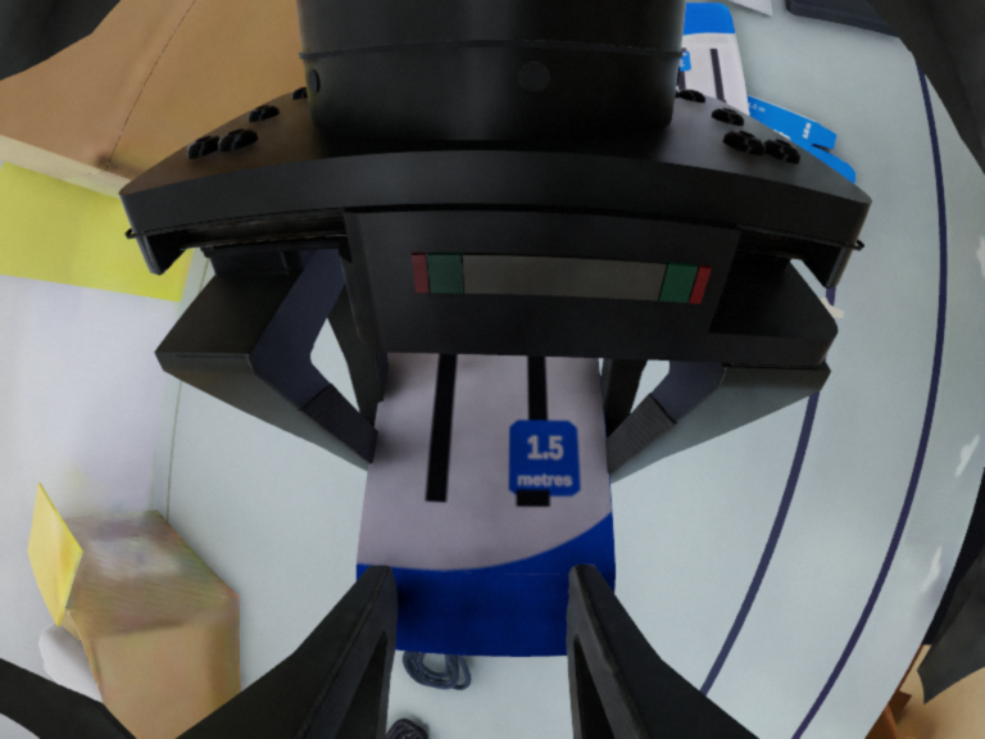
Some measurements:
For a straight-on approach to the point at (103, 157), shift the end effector 23.7cm left and 12.1cm up.
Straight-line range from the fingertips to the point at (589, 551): 2.7cm.
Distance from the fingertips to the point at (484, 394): 5.1cm.
